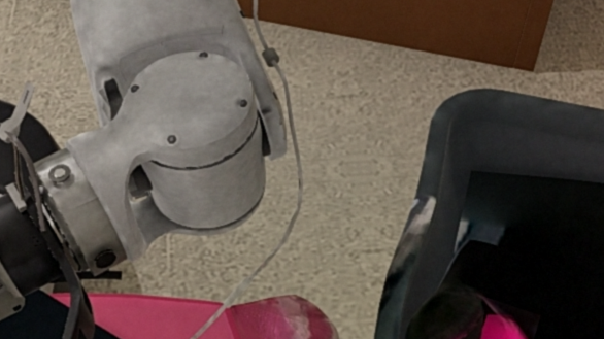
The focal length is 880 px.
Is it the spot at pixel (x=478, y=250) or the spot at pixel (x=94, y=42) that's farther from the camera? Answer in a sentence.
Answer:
Between the spot at pixel (x=478, y=250) and the spot at pixel (x=94, y=42), the greater distance from the camera belongs to the spot at pixel (x=478, y=250).
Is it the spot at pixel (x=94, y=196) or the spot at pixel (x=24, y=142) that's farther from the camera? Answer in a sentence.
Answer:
Between the spot at pixel (x=94, y=196) and the spot at pixel (x=24, y=142), the greater distance from the camera belongs to the spot at pixel (x=24, y=142).
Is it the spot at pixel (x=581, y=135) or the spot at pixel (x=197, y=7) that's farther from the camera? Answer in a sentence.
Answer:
Between the spot at pixel (x=581, y=135) and the spot at pixel (x=197, y=7), the greater distance from the camera belongs to the spot at pixel (x=581, y=135).
